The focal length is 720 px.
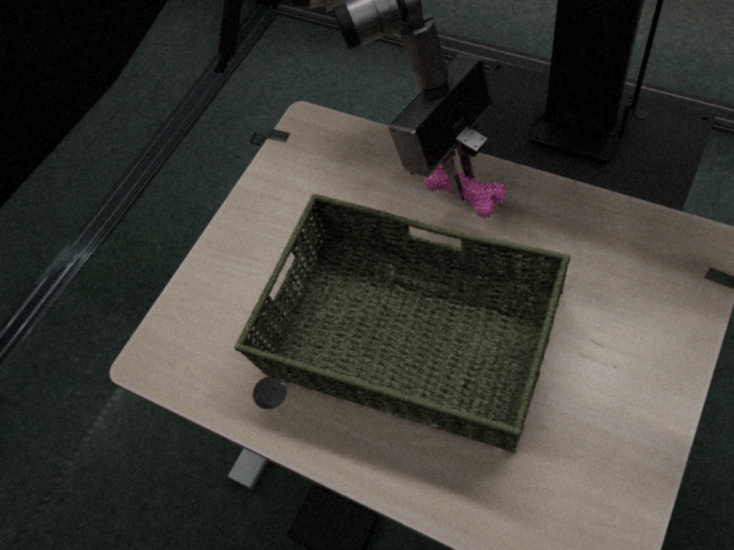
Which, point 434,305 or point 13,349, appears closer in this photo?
point 434,305

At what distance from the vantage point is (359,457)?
38.55 inches

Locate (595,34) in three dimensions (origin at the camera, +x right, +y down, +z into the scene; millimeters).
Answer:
(410, -432, 1299)

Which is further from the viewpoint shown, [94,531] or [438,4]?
[438,4]

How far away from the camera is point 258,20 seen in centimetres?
235.3

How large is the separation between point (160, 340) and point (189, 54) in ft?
4.931

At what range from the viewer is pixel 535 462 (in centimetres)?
94.5

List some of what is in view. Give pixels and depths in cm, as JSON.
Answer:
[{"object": "green woven basket", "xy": [383, 227], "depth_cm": 106.2}]

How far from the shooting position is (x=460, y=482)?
37.20 inches

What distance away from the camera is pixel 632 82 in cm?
200.8

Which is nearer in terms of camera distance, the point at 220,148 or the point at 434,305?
the point at 434,305

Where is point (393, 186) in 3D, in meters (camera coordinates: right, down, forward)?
(0.045, -0.147, 1.199)

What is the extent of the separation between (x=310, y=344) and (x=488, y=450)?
29.7 centimetres

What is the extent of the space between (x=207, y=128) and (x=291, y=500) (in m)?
1.147

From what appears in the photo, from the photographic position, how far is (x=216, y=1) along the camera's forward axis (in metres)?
2.461

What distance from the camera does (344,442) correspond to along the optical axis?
0.992 meters

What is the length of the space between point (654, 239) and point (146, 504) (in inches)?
47.79

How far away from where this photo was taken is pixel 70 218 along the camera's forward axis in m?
2.074
